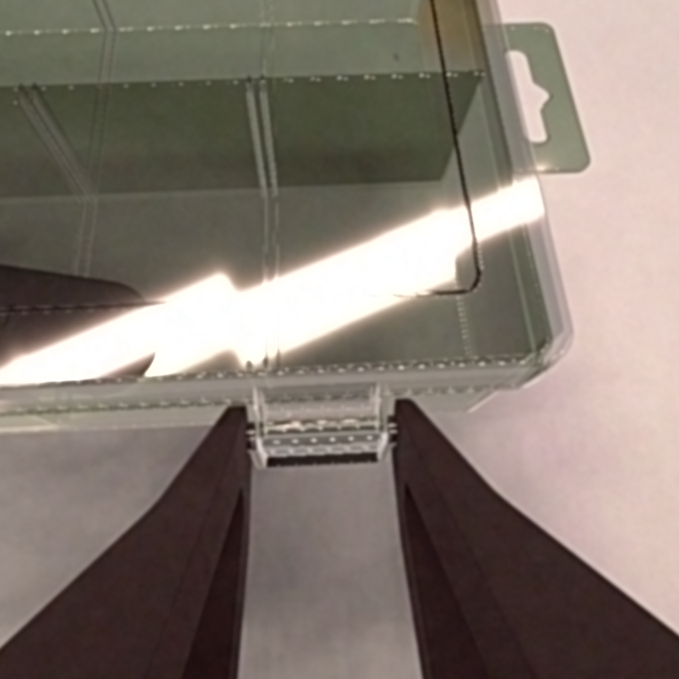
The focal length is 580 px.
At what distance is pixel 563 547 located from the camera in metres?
0.065

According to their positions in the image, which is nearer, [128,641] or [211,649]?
[128,641]

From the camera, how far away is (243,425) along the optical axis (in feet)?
0.328

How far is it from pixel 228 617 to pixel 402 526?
1.27 inches

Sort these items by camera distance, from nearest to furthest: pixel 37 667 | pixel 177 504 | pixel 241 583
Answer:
pixel 37 667 < pixel 177 504 < pixel 241 583

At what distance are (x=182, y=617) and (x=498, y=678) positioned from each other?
0.032 m

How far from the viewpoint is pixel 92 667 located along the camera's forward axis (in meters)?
0.050

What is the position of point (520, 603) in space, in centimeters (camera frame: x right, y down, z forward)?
(1.7, 2.5, 5.7)

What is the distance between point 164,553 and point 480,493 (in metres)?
0.039

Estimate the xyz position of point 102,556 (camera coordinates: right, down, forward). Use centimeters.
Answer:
(-2.6, 2.4, 6.4)

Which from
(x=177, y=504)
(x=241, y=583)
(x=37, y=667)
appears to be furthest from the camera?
(x=241, y=583)

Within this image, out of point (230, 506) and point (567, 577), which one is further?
point (230, 506)

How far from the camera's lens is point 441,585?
0.309 ft

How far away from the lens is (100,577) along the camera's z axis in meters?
0.061

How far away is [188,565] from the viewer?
63 mm

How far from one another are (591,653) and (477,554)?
1.5 centimetres

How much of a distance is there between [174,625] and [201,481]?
23 millimetres

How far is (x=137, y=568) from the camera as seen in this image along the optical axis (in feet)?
0.203

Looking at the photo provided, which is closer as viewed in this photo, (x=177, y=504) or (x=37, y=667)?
(x=37, y=667)

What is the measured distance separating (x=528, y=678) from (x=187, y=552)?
0.035 m

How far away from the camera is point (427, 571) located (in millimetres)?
95

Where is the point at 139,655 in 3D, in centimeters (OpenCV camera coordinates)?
(-1.7, 2.7, 5.1)

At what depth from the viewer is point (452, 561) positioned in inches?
2.83
